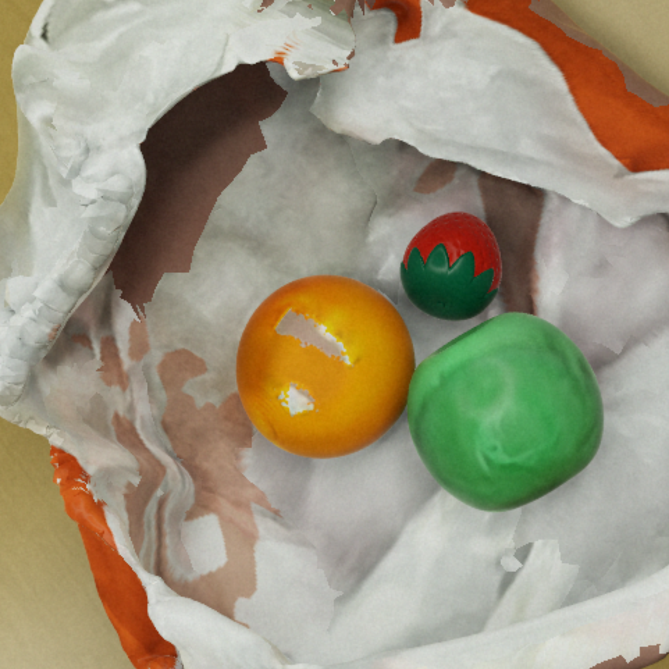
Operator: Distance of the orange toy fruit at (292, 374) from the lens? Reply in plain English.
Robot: 710 mm from the camera.
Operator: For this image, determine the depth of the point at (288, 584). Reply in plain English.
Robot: About 763 mm.
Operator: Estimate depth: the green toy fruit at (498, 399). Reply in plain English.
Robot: The green toy fruit at (498, 399) sits about 688 mm away.
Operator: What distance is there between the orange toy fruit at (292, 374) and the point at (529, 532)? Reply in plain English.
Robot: About 127 mm.
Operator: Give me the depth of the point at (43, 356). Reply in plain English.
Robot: The camera is 673 mm from the point at (43, 356).
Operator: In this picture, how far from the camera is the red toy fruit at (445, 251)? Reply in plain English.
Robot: About 731 mm.
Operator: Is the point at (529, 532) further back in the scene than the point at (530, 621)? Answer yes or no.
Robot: Yes
